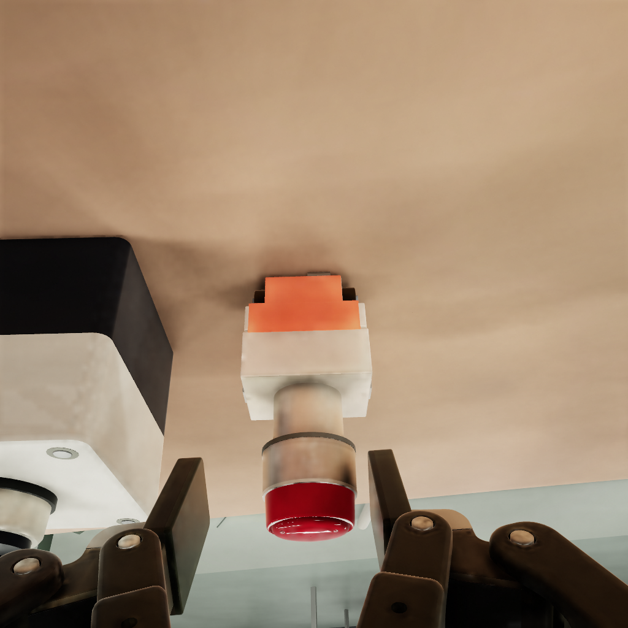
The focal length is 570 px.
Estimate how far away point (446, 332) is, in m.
0.218
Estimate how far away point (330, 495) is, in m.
0.149
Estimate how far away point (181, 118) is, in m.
0.139
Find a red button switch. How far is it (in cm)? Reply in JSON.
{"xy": [304, 361], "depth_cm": 16.8}
